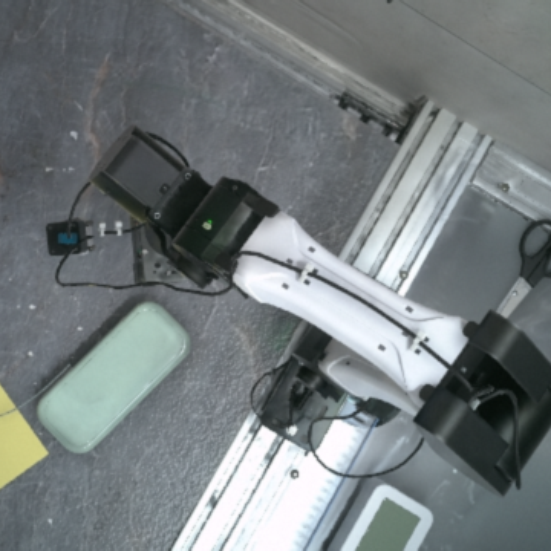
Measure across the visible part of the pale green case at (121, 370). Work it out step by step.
Real size ≈ 17.7 cm
Edges: (47, 428), (180, 326)
Size in pixels = sqrt((180 - 47)^2 + (428 - 326)^2) = 168 px
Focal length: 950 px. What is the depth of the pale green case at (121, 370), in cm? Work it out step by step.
Depth = focal length * real size / size in pixels = 950 * 17.7 / 168 = 100.1 cm
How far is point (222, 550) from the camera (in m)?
1.04
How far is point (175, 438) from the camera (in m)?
1.05
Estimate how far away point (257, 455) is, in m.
1.05
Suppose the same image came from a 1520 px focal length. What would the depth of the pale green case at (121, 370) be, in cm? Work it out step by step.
Depth = focal length * real size / size in pixels = 1520 * 17.7 / 168 = 160.1 cm
